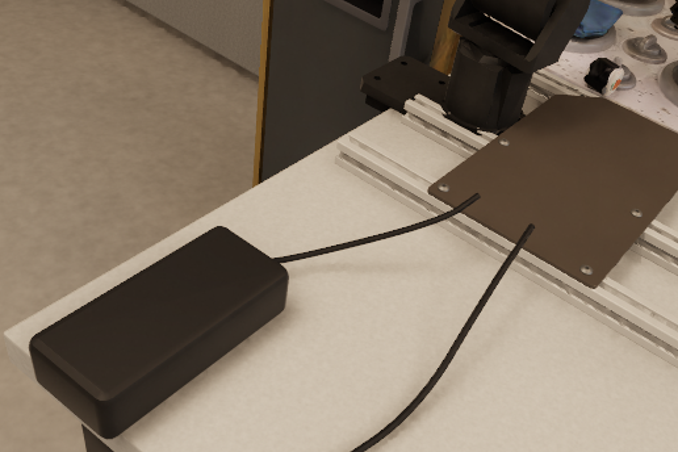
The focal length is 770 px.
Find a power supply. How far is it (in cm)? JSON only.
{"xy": [176, 294], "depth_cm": 40.2}
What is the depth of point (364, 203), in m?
0.540
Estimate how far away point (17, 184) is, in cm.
145.7
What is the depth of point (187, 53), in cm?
190.5
